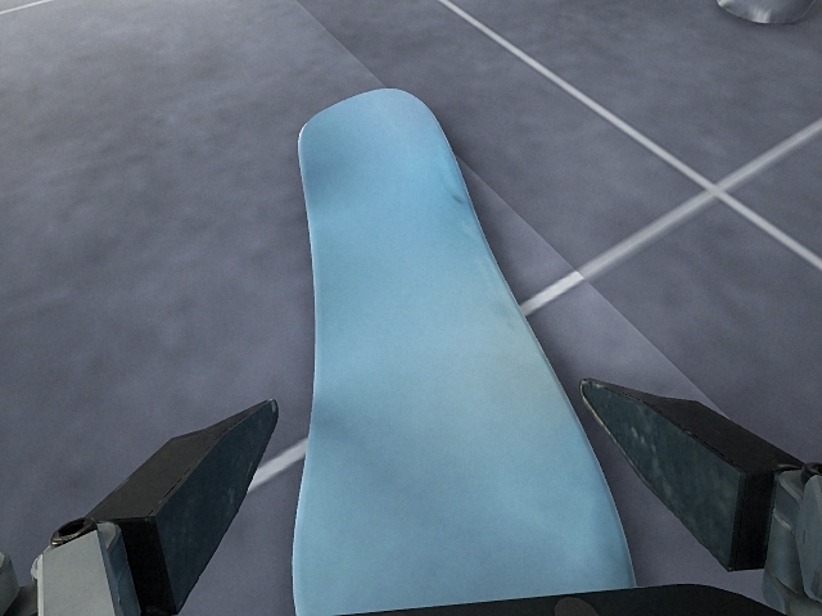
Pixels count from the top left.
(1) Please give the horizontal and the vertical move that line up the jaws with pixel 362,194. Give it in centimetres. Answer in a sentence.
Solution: I'd say 2.6 centimeters left and 6.9 centimeters up.
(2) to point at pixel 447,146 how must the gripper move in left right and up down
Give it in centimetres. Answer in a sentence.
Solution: The offset is 1.4 centimeters right and 9.3 centimeters up.
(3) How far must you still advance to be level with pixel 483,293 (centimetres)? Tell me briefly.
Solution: Roughly 1.5 centimeters.
